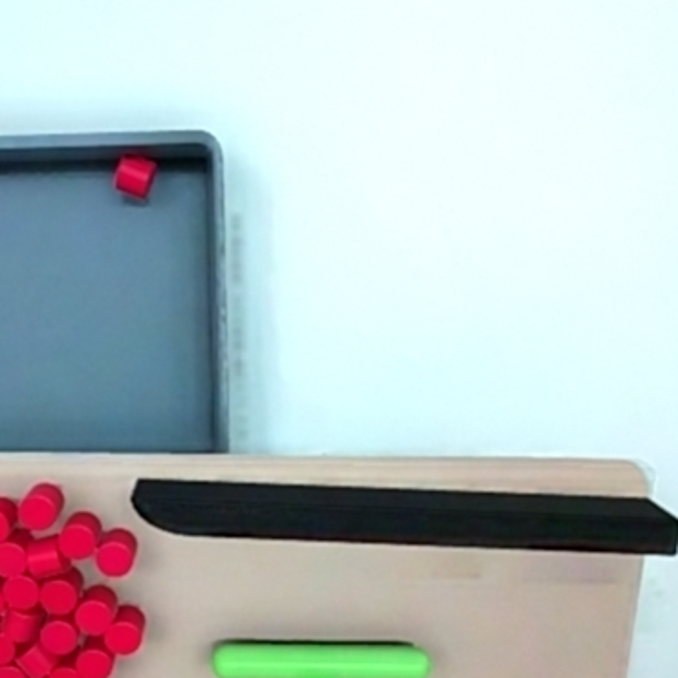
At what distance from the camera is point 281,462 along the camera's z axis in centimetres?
9.8

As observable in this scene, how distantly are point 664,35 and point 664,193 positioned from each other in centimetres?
2.4

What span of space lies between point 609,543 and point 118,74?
0.101 meters

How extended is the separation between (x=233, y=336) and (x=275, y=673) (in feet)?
0.175

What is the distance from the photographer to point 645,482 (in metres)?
0.106

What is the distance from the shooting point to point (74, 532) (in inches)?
3.41

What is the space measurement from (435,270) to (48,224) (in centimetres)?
6.5

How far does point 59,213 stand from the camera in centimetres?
9.8

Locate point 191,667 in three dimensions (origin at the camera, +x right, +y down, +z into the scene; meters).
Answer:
(-0.025, 0.054, 0.100)

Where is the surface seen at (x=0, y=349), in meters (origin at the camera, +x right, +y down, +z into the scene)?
(-0.058, 0.002, 0.100)

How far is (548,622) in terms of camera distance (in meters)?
0.108

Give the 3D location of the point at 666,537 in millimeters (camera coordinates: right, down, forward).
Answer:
(44, 28, 100)

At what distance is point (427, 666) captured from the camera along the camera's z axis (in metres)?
0.100

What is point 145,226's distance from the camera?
0.101m

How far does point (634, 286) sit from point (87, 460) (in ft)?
0.310

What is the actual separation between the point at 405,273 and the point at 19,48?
0.073 m

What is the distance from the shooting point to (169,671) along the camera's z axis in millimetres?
100

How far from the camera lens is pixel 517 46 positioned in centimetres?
10.8
